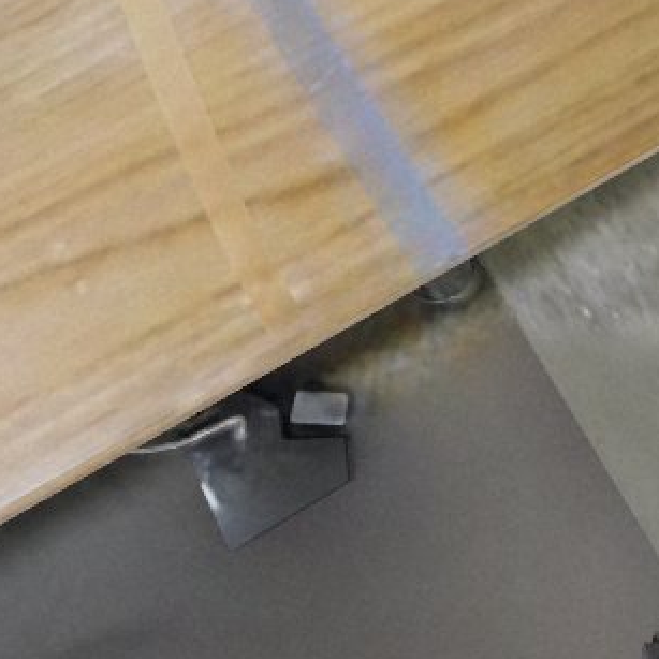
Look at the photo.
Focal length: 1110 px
Q: Where along the depth axis is pixel (215, 552), counting from the camera, in feet? A rough figure will do. Write numbers in words.
A: Four feet.
Q: The light grey block at (323, 408) or pixel (323, 125): which one is farther away from the camera?
A: The light grey block at (323, 408).
Q: Give me the depth of pixel (535, 344). In feet, please. A rough figure will do. Write numbers in words.
A: Four feet.
Q: Between pixel (481, 183) and pixel (587, 293), which is at greater depth?
A: Pixel (587, 293).
Q: what is distance of pixel (597, 503) to the camera
In feet, please. A rough figure will do. Write numbers in words.
A: Four feet.
Q: Does pixel (524, 451) fall at a range of less than 1.9 feet from the camera? (Y/N)
A: N.
